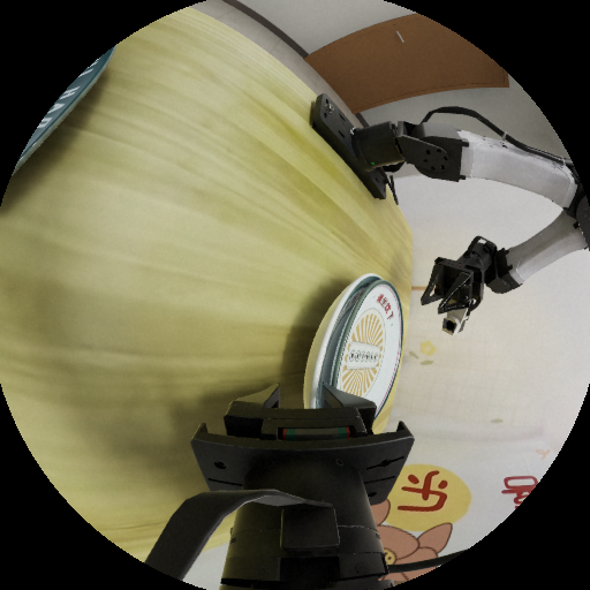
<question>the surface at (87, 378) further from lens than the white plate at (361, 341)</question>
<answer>no</answer>
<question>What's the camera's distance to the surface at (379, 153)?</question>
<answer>22 cm or so.</answer>
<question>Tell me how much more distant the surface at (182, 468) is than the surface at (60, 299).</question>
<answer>5 cm.</answer>
